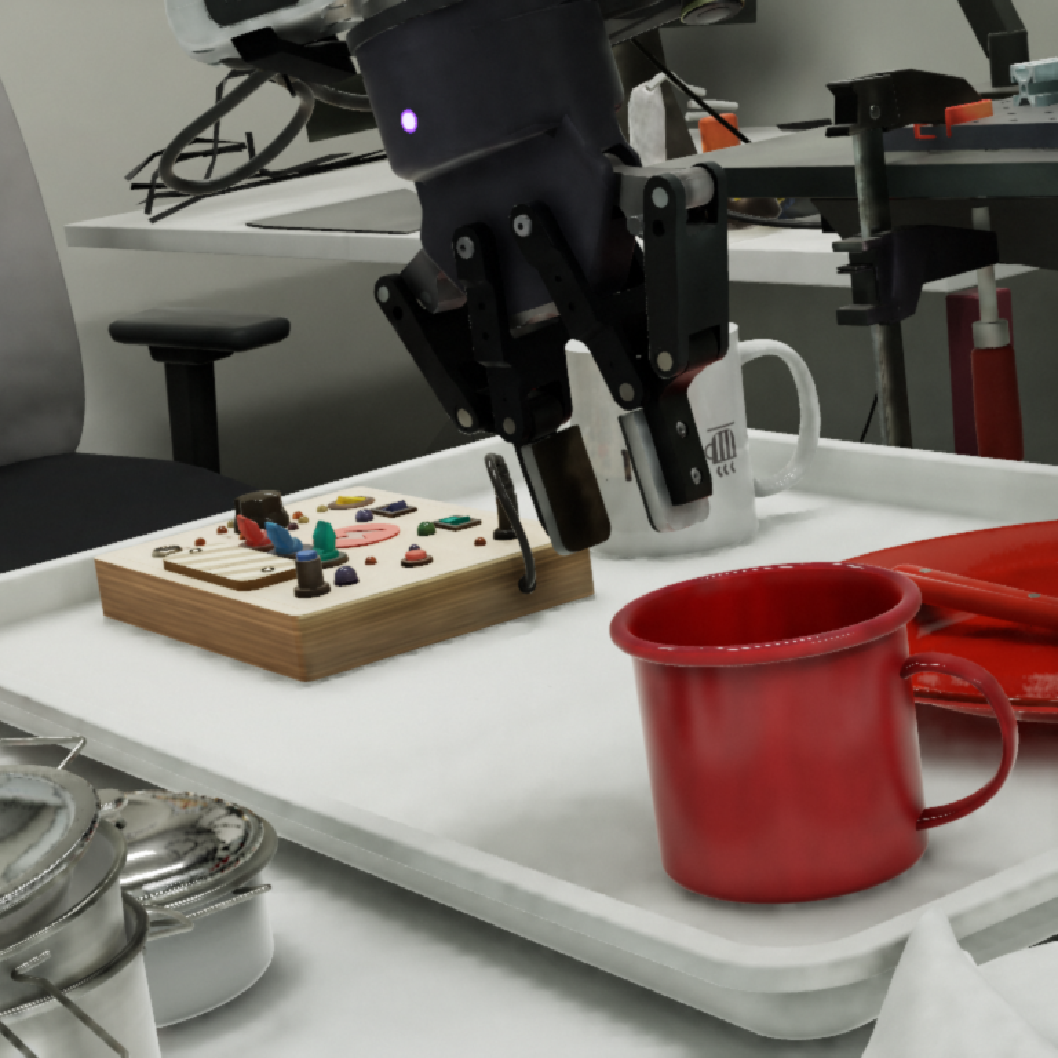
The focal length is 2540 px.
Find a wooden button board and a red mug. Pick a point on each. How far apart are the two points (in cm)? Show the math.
Wooden button board: at (212, 586), depth: about 109.8 cm
Red mug: at (795, 795), depth: about 72.3 cm
Offset in the image plane: about 19.3 cm
Depth offset = 109.8 - 72.3 = 37.5 cm
Total distance = sqrt(offset in the image plane^2 + depth offset^2) = sqrt(19.3^2 + 37.5^2) = 42.2 cm
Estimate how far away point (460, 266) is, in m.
0.779
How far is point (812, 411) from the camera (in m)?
1.189
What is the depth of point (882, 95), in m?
1.276
